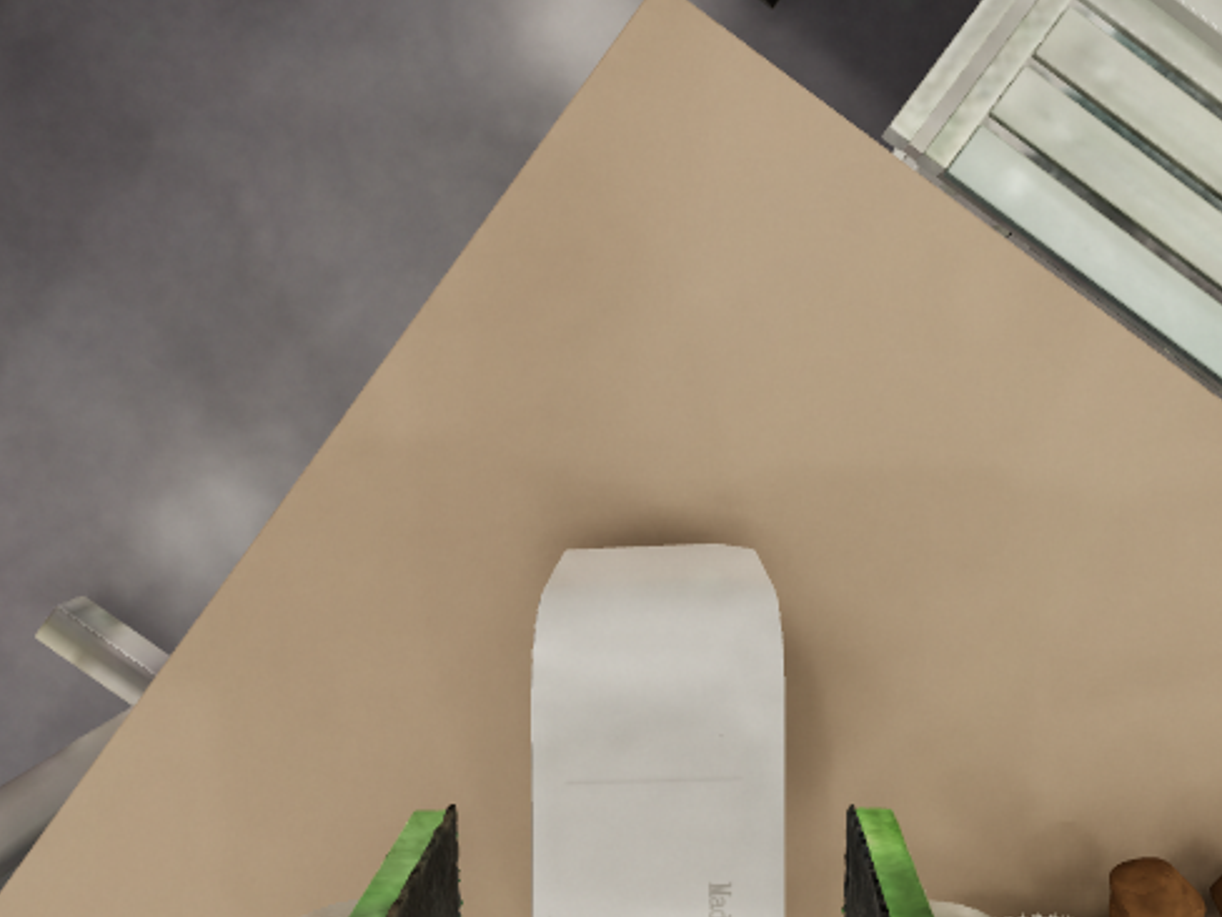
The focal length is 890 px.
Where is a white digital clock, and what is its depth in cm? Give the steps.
Location: (662, 755)
Edge pixels: (530, 816), (783, 816)
Size in the image = 783 - 530 = 253 px
True size ≈ 4.6 cm
Distance from the camera = focal length × true size / size in the image = 890 × 4.6 / 253 = 16.2 cm
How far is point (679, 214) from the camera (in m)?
0.226
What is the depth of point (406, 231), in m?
1.100
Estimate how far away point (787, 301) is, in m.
0.227
